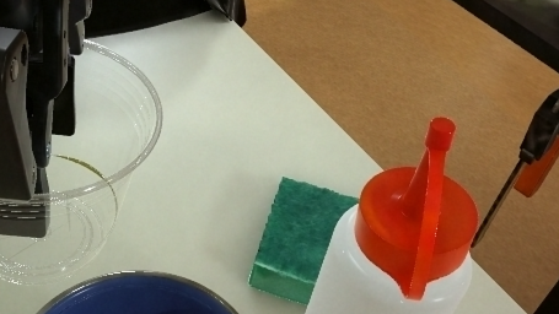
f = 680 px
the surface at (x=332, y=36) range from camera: 2.1 meters
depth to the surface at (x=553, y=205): 1.7 meters
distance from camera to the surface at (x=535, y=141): 0.6 meters
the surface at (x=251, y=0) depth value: 2.2 meters
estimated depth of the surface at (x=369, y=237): 0.2 meters
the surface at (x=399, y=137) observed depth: 1.8 meters
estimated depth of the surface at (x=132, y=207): 0.4 meters
